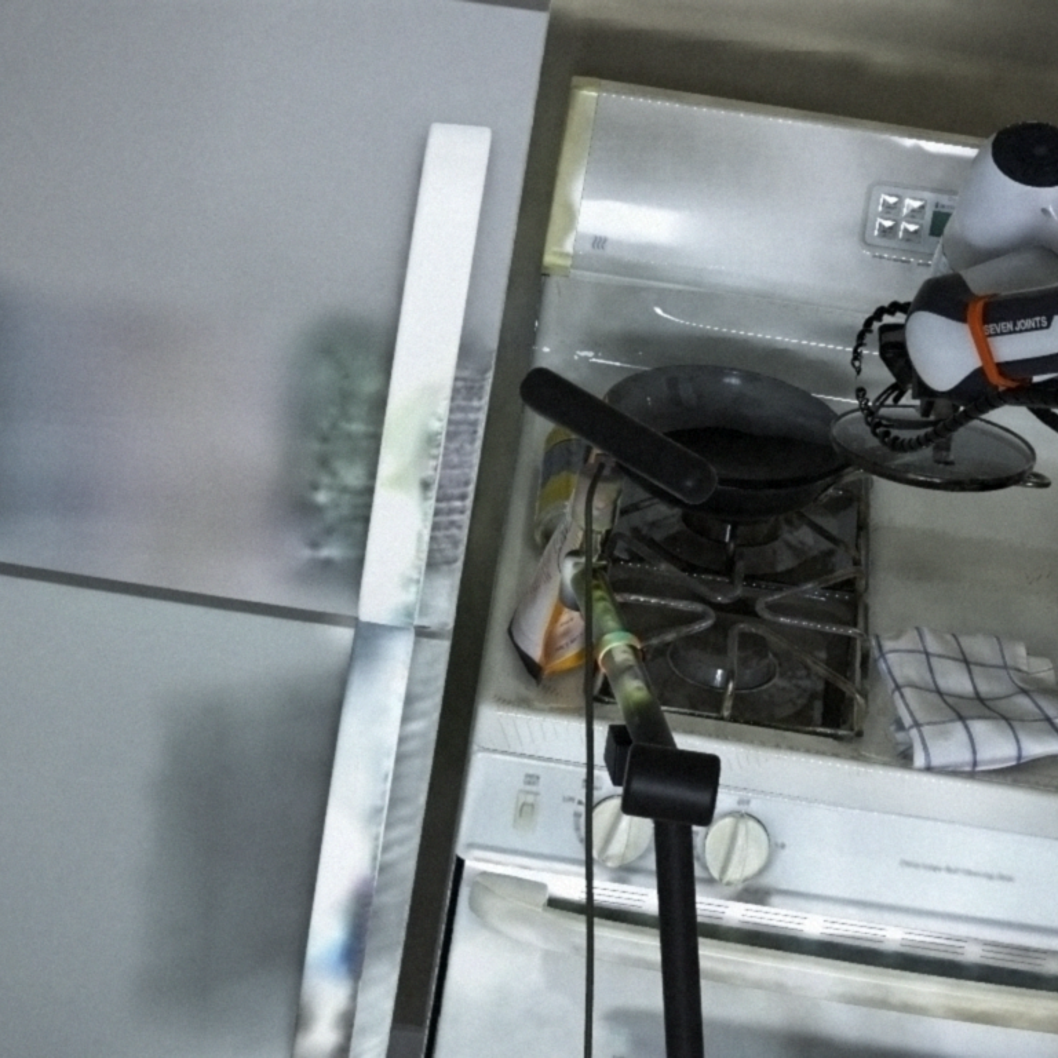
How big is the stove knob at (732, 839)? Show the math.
Actual span ≈ 5.5 cm
Edges: (721, 817), (752, 878)
Span in pixels = sqrt((752 - 721)^2 + (878 - 817)^2) = 68 px
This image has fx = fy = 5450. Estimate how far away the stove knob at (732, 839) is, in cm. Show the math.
Depth = focal length * actual span / span in pixels = 5450 * 5.5 / 68 = 440.8 cm
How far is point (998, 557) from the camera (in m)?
4.45
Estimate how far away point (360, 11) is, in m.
3.74
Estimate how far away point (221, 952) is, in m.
4.13
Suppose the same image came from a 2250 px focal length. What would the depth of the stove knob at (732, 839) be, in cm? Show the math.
Depth = focal length * actual span / span in pixels = 2250 * 5.5 / 68 = 182.0 cm
